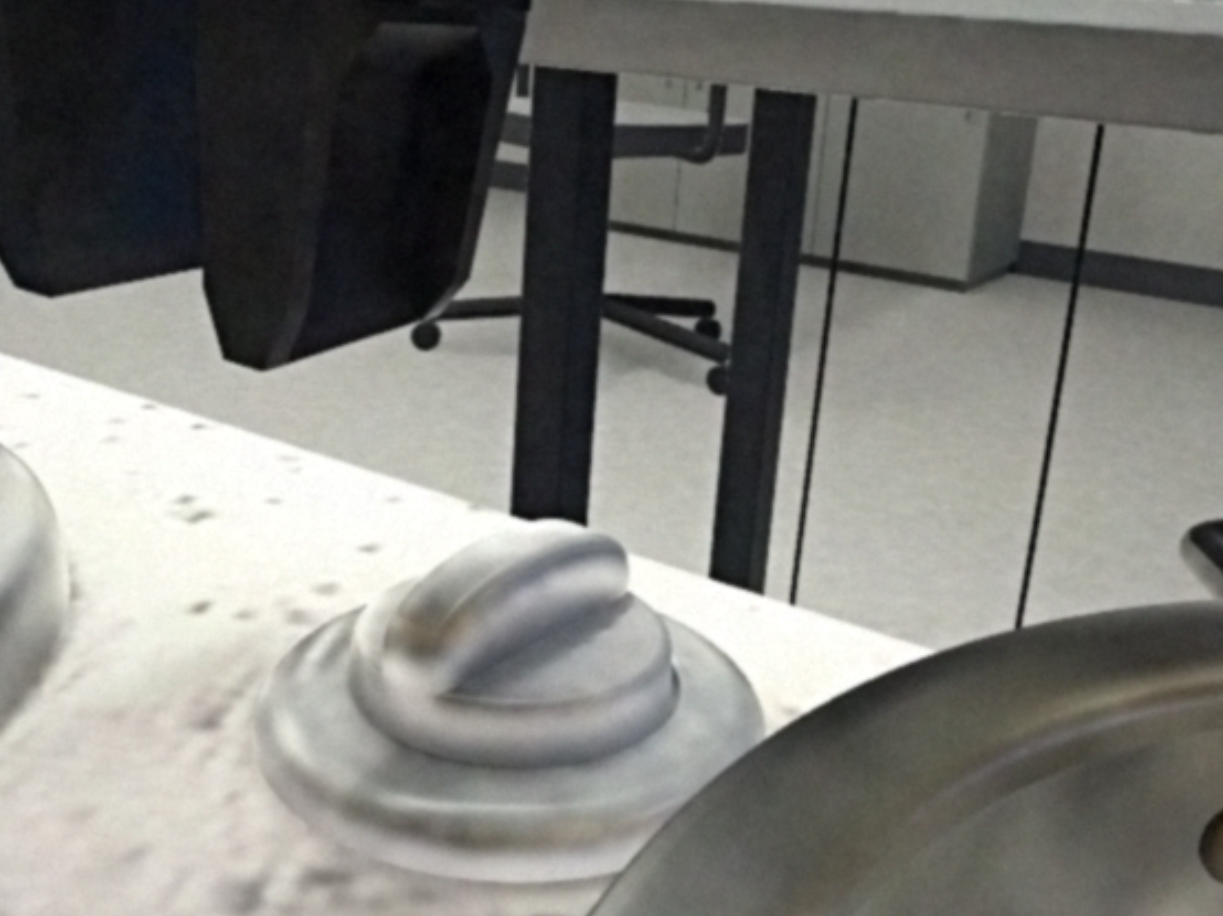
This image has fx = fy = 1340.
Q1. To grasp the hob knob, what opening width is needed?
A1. 3.3 centimetres

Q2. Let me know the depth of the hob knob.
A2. 13.2 centimetres

